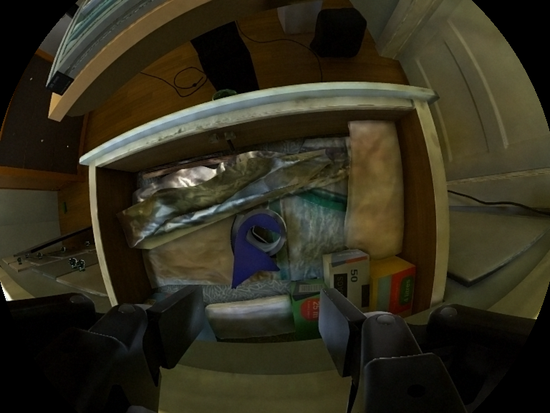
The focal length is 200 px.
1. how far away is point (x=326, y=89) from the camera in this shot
Roughly 14.3 centimeters
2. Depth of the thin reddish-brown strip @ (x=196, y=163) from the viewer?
Roughly 24.1 centimeters
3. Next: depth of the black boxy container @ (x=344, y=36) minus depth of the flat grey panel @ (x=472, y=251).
Roughly 49.6 centimeters
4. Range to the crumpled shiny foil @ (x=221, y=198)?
Roughly 22.8 centimeters
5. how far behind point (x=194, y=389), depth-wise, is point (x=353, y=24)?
Roughly 54.0 centimeters
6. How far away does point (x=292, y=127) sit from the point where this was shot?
Roughly 20.4 centimeters
